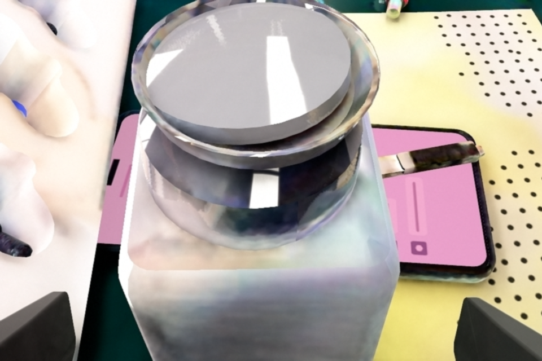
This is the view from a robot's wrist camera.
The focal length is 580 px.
To reach the tweezers, the hand has to go right.
Along the camera's viewing axis, the tweezers is 243 mm out.
You point straight at point (219, 60) after moving 7 mm to the left and 52 mm up.
The remaining forward travel before the fingers are even with point (10, 238) is 73 mm.
